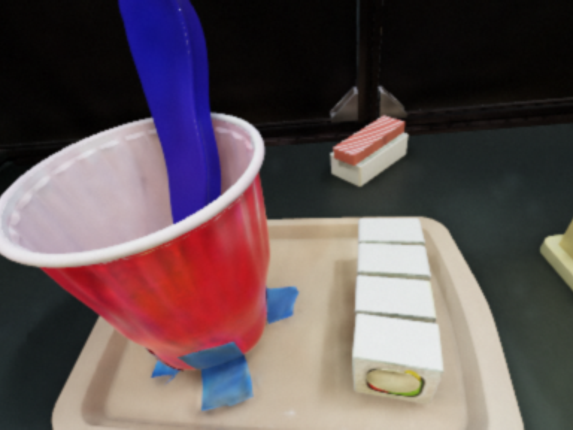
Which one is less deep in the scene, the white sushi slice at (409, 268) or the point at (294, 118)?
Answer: The white sushi slice at (409, 268)
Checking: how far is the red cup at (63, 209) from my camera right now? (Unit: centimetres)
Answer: 14.9 cm
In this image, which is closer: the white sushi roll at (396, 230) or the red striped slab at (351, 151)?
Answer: The white sushi roll
